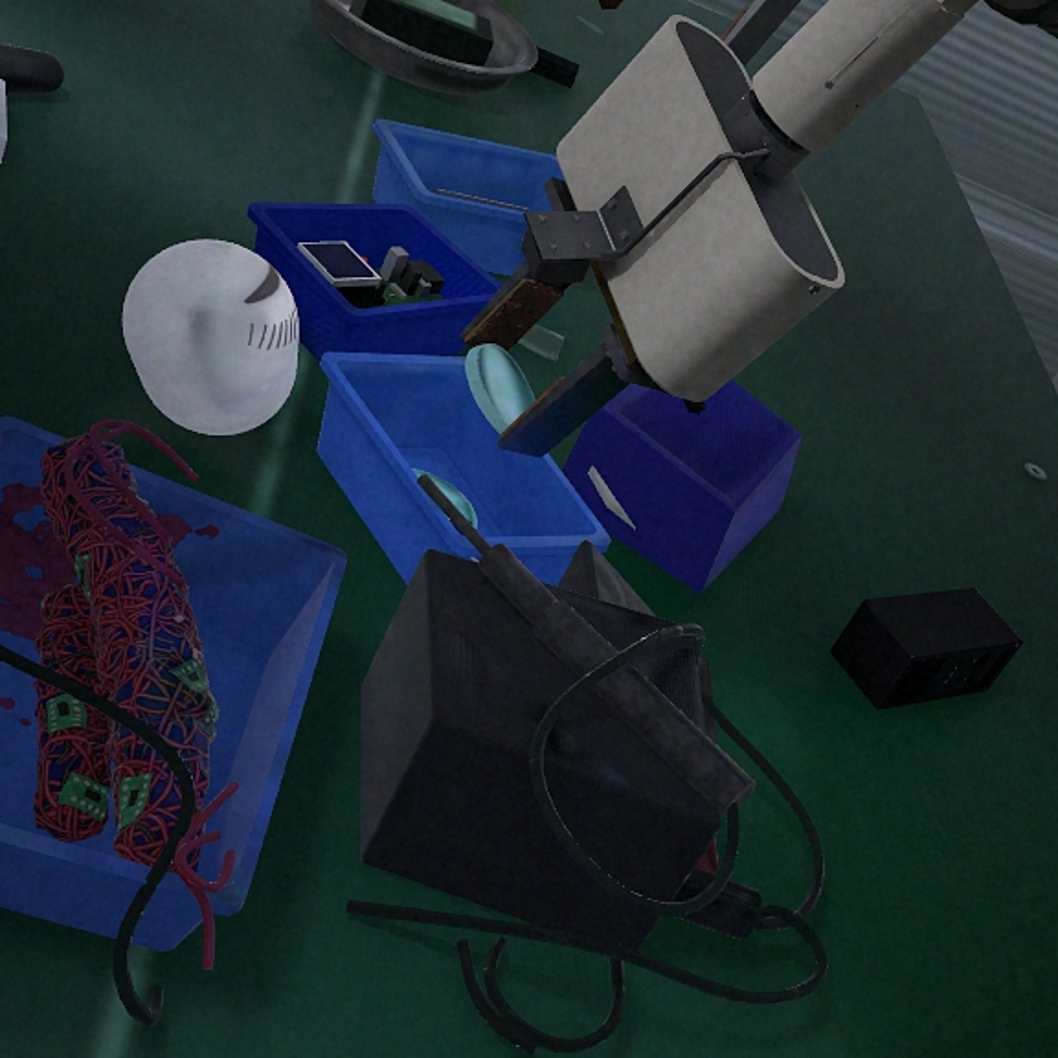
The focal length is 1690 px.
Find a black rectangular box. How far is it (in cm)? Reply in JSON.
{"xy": [956, 649], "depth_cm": 89.3}
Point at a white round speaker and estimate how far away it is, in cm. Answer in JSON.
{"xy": [193, 340], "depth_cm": 75.8}
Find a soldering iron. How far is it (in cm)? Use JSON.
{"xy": [693, 768], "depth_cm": 63.1}
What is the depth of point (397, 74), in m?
1.24
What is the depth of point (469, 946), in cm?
63.4
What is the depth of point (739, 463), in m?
0.91
